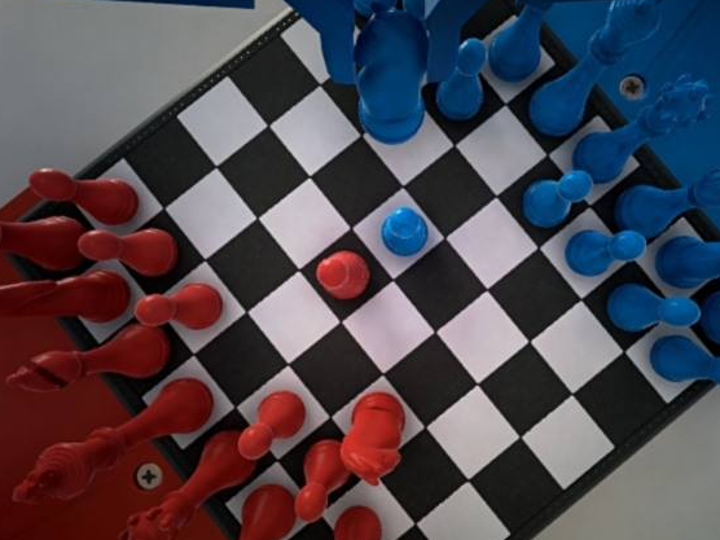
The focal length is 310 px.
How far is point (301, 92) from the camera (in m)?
0.10
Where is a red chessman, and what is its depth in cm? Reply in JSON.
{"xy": [214, 477], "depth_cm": 8.4}
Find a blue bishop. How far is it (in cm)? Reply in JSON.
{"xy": [654, 215], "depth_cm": 9.1}
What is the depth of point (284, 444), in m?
0.10
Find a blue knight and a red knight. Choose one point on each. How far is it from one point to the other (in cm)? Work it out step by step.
Blue knight: pixel (390, 88), depth ≈ 6.7 cm
Red knight: pixel (364, 455), depth ≈ 7.1 cm
Offset in the image plane ≈ 8.2 cm
Depth offset = 7.1 - 6.7 = 0.4 cm
Total distance = sqrt(offset in the image plane^2 + depth offset^2) = sqrt(8.2^2 + 0.4^2) = 8.2 cm
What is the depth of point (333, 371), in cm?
10.0
